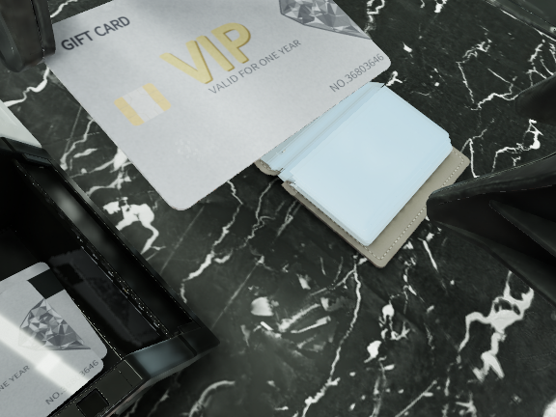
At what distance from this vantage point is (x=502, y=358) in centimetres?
29.3

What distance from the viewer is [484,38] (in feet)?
1.391

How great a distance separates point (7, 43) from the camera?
0.120 metres

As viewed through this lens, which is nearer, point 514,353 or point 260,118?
point 260,118

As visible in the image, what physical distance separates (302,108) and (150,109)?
4.0cm

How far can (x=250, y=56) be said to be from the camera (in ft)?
0.485

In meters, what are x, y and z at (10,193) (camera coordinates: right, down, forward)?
(-0.117, -0.007, 0.244)

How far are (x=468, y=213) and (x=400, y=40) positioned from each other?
20.1 cm

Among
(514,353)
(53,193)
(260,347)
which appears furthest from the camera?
(514,353)

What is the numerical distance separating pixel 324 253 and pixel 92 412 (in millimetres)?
161

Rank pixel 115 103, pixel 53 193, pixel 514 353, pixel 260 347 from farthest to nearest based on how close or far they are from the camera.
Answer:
pixel 514 353 > pixel 260 347 > pixel 53 193 > pixel 115 103

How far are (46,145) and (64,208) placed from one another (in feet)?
0.264

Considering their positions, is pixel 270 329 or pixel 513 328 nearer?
pixel 270 329

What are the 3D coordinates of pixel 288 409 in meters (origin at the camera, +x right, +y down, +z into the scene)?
(0.004, 0.090, 0.253)

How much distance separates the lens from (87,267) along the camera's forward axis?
0.793 ft

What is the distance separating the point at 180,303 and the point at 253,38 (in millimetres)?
120

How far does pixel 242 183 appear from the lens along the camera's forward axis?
12.14 inches

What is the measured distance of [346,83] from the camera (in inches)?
6.17

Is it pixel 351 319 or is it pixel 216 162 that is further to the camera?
pixel 351 319

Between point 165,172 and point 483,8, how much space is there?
1.300 feet

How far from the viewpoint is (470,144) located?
365mm

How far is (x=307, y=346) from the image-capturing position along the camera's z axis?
10.66 inches

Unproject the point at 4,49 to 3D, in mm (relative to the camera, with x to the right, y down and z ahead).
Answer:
(-60, -35, 123)
